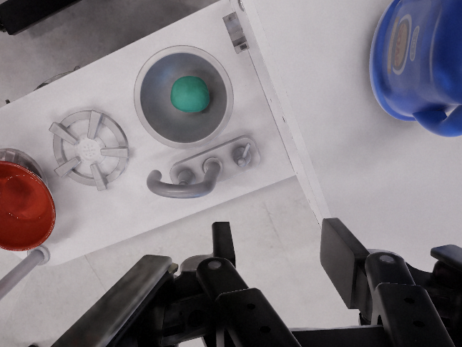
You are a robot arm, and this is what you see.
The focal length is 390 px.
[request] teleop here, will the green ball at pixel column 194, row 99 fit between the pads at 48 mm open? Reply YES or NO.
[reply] NO
